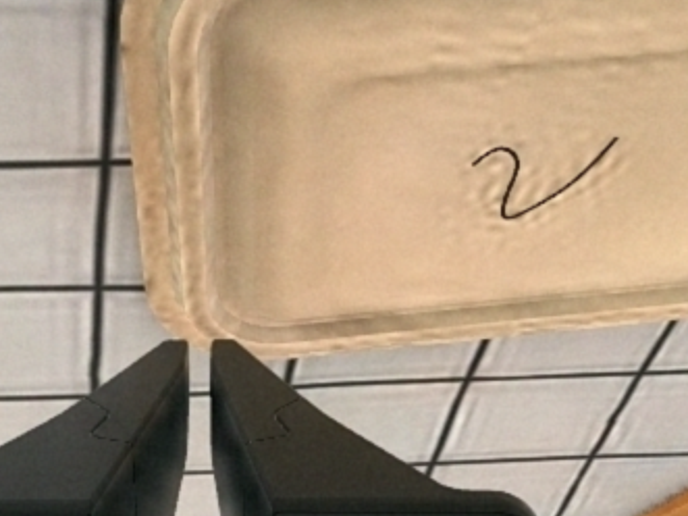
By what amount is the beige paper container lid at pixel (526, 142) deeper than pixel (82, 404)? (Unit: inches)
About 2.9 in.

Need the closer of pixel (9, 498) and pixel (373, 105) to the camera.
Pixel (9, 498).

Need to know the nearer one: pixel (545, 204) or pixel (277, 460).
Pixel (277, 460).

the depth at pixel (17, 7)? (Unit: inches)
About 7.4 in.

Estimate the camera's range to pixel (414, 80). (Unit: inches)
About 8.0 in.

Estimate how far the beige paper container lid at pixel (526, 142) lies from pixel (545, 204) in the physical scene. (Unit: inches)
About 0.7 in.

